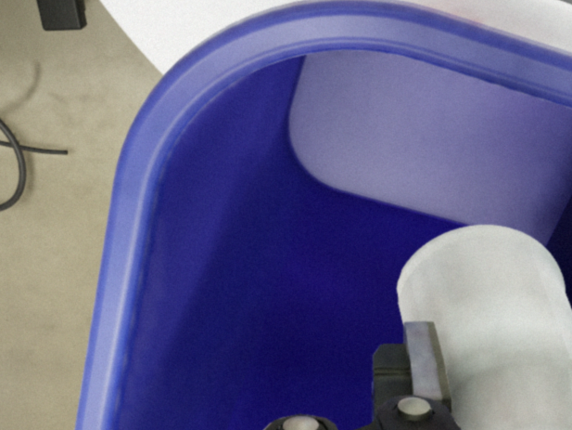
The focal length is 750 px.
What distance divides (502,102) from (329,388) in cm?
28.0

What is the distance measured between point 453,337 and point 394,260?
1.344 ft

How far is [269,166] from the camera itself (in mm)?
559

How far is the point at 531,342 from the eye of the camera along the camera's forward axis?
15.0 cm

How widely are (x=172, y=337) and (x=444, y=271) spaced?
0.207 metres

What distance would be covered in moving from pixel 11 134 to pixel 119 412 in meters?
1.286

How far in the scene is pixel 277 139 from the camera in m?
0.585

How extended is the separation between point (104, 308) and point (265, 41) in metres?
0.105

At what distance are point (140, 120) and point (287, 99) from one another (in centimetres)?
37.3

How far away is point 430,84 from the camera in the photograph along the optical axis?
0.586 m

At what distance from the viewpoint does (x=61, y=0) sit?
4.068 ft

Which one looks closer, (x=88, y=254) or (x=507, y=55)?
(x=507, y=55)

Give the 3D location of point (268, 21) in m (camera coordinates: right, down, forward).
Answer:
(-0.005, -0.051, 0.202)

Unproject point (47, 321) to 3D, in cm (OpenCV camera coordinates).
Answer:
(-52.3, 23.5, 167.4)

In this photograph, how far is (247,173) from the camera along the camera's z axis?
0.468 meters

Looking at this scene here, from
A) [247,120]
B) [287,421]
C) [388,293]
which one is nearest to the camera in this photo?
[287,421]

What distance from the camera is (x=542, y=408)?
0.453ft

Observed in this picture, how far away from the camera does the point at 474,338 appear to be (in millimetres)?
155

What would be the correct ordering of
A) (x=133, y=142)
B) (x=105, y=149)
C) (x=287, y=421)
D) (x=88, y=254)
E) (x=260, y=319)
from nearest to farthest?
1. (x=287, y=421)
2. (x=133, y=142)
3. (x=260, y=319)
4. (x=105, y=149)
5. (x=88, y=254)

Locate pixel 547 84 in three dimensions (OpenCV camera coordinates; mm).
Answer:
(70, -35, 201)

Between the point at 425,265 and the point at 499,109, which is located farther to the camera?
the point at 499,109

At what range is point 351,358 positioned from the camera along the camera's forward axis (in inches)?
18.21

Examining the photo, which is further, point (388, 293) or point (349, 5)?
point (388, 293)
